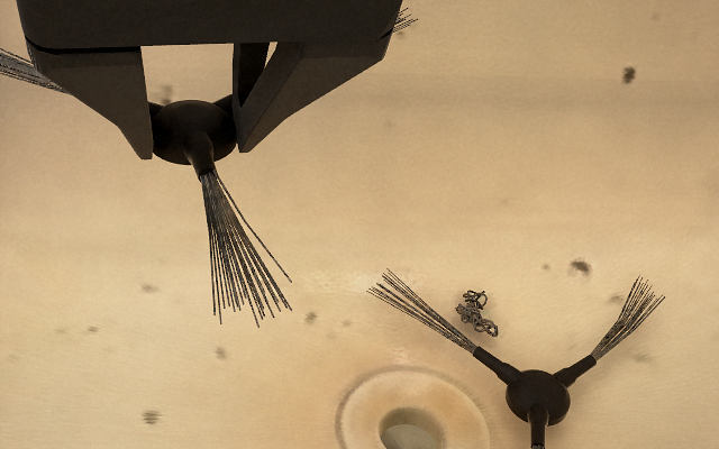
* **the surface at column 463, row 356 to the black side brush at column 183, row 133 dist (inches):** 7
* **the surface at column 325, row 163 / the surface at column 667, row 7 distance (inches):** 7
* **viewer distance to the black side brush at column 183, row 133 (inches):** 9
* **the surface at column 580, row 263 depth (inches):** 16
